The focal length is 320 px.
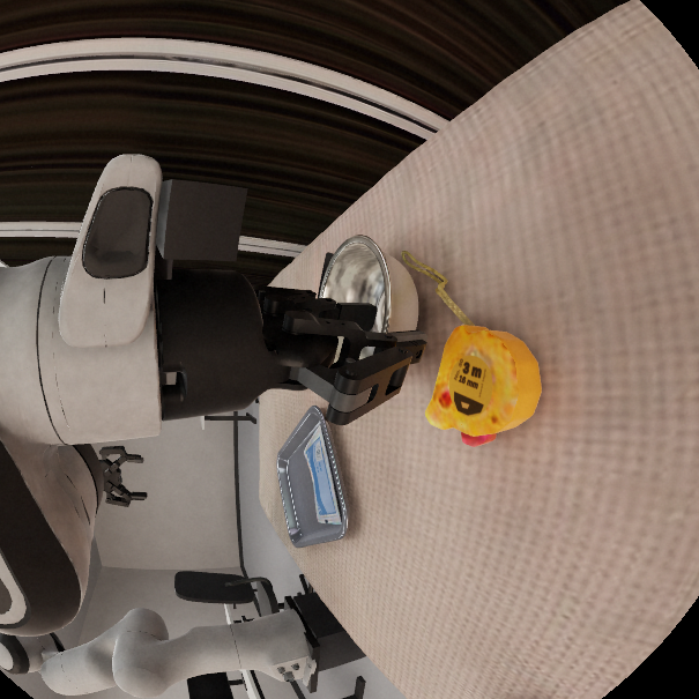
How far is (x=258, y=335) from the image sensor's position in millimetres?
133

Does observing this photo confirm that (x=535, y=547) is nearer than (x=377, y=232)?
Yes

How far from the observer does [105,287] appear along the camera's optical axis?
8.3cm

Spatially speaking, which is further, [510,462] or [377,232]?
[377,232]

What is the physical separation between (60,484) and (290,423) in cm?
49.4

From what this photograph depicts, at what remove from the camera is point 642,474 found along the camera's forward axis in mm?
107

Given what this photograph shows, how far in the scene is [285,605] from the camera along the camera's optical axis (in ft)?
1.803

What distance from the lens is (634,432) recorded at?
116 mm

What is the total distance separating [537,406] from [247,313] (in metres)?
0.174

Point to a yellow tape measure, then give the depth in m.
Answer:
[496, 380], 0.171 m

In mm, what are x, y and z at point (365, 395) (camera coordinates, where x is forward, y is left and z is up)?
(144, -7, -21)

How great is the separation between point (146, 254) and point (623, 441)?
0.231 metres

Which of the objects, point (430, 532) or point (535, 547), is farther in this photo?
point (430, 532)

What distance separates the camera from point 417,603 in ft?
0.786

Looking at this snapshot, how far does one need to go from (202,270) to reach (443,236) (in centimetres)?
19.8

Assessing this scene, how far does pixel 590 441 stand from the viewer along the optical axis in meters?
0.139

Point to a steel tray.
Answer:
[305,529]

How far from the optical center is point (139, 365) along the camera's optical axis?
96mm

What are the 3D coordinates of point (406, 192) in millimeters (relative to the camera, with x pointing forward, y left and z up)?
(294, -60, 158)
